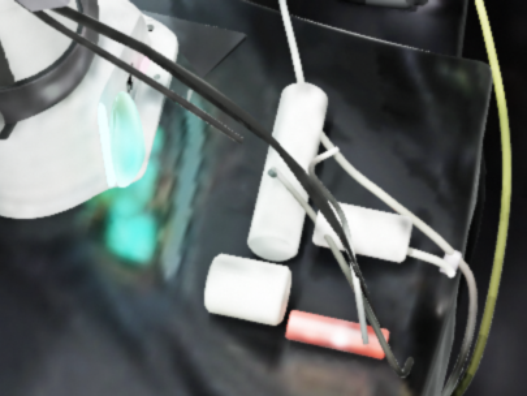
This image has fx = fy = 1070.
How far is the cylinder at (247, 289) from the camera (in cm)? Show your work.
Actual size: about 6.1 cm
Endpoints: (206, 281), (288, 297)
Apparent size = sqrt((288 - 206)^2 + (297 - 281)^2) = 84 px
Distance = focal length * actual size / apparent size = 1070 * 6.1 / 84 = 77.7 cm
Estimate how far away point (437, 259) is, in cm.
78.1
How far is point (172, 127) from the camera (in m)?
0.877
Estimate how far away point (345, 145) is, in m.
0.868
